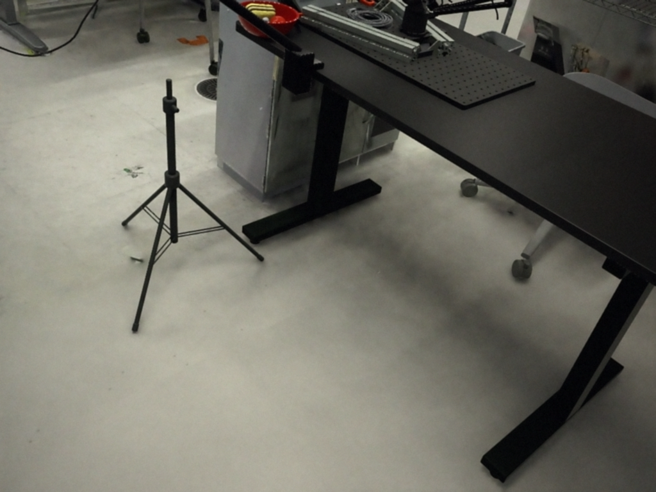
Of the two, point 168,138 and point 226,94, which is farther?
point 226,94

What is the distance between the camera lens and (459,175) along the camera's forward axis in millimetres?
2536

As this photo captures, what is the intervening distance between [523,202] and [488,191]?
1366 mm

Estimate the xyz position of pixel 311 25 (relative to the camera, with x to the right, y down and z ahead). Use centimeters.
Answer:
(-4.4, -57.3, 163.5)

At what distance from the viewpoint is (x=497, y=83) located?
4.941ft

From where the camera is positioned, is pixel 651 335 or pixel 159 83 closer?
pixel 651 335

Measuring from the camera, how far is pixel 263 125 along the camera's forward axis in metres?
2.037

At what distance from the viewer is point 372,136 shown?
243.2cm

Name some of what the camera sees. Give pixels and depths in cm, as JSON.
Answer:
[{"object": "light stand", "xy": [170, 102], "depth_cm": 152.2}]

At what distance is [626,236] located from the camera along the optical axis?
1076 mm

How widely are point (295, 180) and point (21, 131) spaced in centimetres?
104.8

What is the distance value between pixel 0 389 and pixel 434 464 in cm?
105.2

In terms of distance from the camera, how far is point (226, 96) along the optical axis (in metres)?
2.132

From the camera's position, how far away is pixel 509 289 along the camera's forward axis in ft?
6.694

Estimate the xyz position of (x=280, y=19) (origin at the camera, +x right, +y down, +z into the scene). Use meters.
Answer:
(-0.119, -0.567, 1.571)

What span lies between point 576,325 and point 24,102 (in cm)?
220.7

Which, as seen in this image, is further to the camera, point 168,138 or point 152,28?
point 152,28

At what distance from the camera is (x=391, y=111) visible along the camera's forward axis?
52.55 inches
